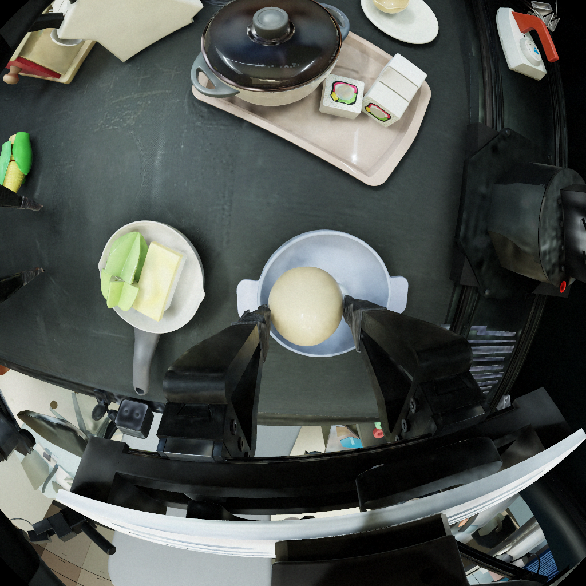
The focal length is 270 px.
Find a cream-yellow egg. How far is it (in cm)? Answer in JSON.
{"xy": [315, 314], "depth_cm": 12.4}
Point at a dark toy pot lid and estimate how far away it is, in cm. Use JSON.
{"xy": [280, 36], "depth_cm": 14.2}
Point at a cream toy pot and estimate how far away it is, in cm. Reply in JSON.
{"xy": [199, 61], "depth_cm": 16.1}
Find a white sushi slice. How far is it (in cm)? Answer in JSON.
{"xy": [379, 107], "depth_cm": 20.1}
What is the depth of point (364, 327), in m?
0.119
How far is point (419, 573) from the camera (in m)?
0.020
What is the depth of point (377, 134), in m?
0.236
